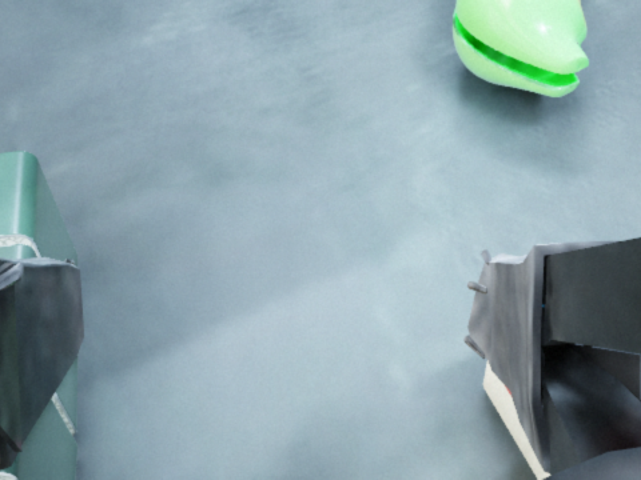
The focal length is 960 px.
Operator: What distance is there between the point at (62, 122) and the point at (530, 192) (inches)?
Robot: About 4.7 in
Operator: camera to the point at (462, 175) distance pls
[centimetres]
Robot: About 22.8 cm
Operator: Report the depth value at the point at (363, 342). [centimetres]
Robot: About 20.1 cm
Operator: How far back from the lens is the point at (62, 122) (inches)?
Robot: About 9.6 in
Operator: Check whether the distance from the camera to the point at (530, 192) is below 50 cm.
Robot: Yes
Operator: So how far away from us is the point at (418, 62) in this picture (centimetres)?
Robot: About 25.2 cm
